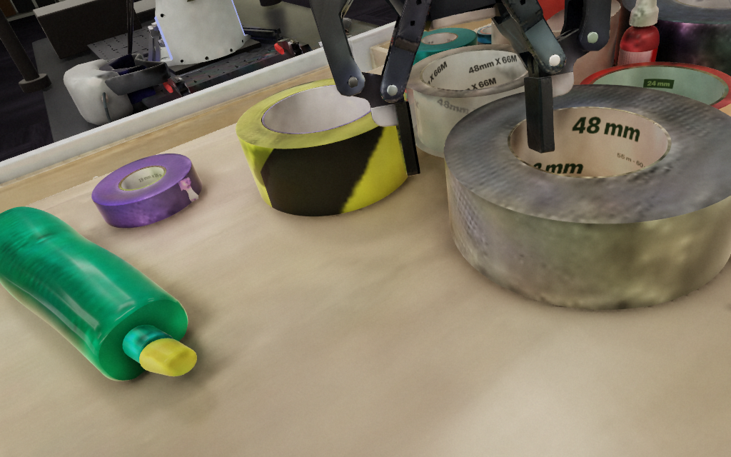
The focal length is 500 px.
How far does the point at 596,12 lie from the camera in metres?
0.227

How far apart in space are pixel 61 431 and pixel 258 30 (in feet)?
2.879

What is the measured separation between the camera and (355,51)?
0.821m

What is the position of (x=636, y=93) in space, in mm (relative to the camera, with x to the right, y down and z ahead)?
(150, -75, 276)

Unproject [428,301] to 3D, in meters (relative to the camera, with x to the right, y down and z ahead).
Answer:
(0.031, 0.036, 0.242)

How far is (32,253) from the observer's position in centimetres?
27.7

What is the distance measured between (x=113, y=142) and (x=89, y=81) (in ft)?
0.464

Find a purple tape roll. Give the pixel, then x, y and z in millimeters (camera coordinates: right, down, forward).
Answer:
(177, 186), at (-131, -29, 345)

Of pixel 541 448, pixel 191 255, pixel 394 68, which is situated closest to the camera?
pixel 541 448

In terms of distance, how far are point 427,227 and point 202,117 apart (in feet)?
1.738

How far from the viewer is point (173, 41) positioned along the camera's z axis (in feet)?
2.929

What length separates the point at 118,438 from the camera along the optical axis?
0.209 m

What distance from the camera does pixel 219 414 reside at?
0.210m

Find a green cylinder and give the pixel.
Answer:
(132, 308)

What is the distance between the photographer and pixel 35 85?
1010mm

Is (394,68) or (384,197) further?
(384,197)

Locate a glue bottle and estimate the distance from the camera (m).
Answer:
[632,47], 0.359 m

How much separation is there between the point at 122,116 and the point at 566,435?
32.05 inches

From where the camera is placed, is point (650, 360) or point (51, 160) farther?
point (51, 160)

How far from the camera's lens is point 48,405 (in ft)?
0.755
